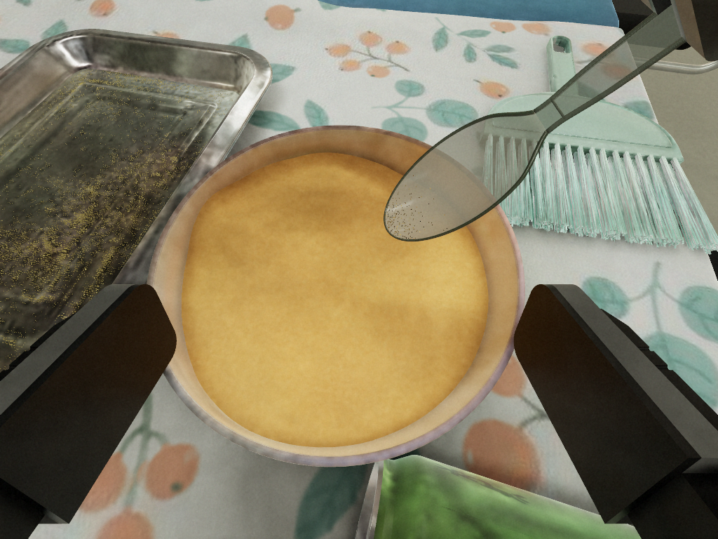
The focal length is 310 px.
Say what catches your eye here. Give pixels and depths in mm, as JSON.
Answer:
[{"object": "grey spoon", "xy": [484, 160], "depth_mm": 89}]

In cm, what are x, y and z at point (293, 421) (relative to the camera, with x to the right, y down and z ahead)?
(-1.8, 4.1, 8.3)

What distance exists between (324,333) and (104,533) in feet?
0.35

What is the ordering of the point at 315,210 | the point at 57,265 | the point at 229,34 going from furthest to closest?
the point at 229,34
the point at 57,265
the point at 315,210

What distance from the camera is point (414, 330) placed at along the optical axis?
10.5 centimetres

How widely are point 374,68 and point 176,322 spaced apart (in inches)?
9.31

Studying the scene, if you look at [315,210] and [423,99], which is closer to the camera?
[315,210]

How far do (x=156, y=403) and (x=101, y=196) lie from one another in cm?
12.7

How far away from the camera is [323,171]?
0.413 feet

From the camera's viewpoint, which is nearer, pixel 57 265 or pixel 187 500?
pixel 187 500

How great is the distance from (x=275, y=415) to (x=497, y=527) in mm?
59

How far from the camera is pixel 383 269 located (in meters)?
0.12

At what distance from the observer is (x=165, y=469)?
0.12 meters

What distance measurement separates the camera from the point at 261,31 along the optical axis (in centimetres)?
26.1

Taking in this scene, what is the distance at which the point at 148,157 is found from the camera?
0.19 meters

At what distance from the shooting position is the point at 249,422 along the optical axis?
81 millimetres

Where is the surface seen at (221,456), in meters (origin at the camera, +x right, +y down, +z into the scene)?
(-0.053, 0.073, 0.120)

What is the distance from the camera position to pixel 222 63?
218mm
